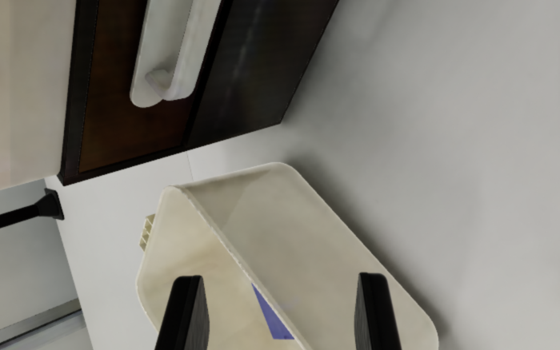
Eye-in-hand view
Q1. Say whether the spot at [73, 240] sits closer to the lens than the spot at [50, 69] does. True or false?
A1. False

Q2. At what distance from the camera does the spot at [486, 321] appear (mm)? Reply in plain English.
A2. Looks like 366mm.

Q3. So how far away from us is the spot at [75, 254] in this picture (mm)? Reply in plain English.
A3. Roughly 1046mm.

